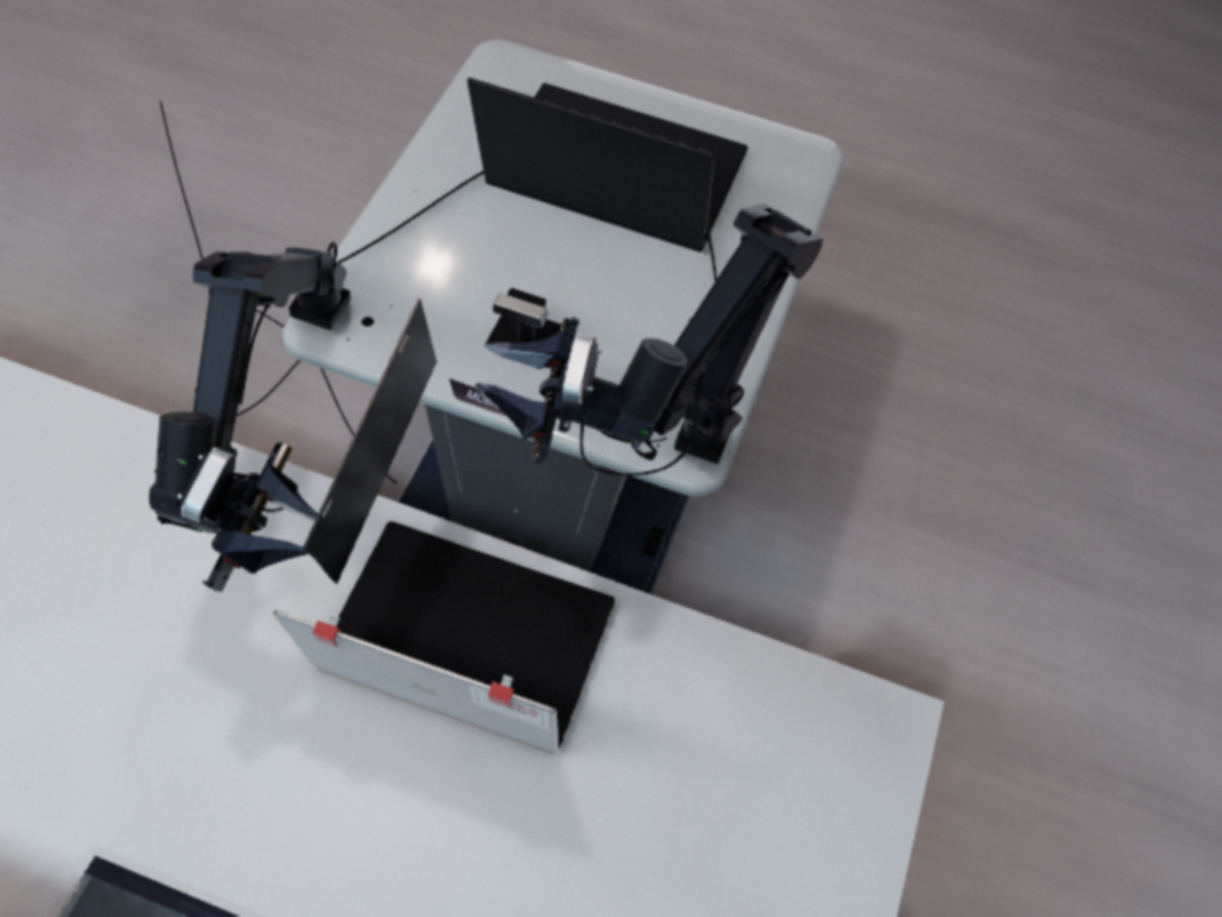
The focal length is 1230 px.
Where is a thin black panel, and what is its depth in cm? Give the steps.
Pixel: (357, 467)
Opposite edges: (319, 566), (427, 325)
Size in pixels = sqrt((427 - 319)^2 + (566 - 325)^2) = 264 px
True size: about 29.9 cm
Distance = focal length * true size / size in pixels = 1230 * 29.9 / 264 = 139.3 cm
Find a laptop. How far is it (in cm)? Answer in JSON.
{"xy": [482, 612], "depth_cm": 158.7}
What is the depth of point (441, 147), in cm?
207.4
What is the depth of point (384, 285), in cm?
189.4
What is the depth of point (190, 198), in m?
2.967
